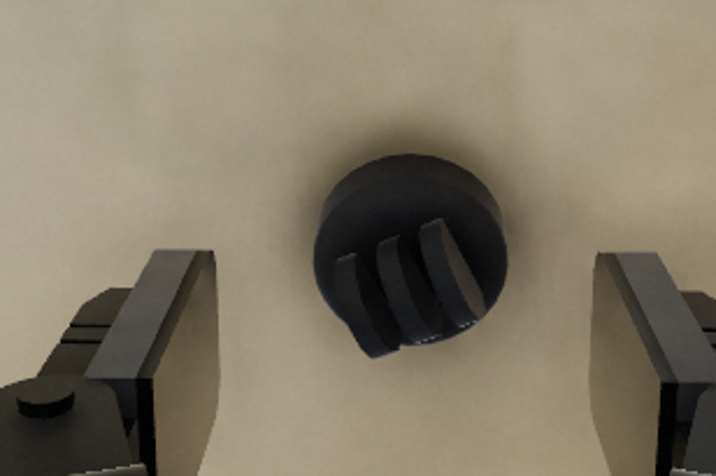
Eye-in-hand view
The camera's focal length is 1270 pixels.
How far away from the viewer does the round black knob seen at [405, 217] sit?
16.8 cm, roughly.
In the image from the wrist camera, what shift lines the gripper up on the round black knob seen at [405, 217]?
The move is 0.0 cm right and 0.9 cm up.
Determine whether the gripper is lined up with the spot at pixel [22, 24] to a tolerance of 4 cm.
no
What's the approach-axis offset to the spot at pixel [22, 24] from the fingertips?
2.5 cm from the fingertips.
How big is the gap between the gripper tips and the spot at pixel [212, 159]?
About 4.2 cm straight-line.
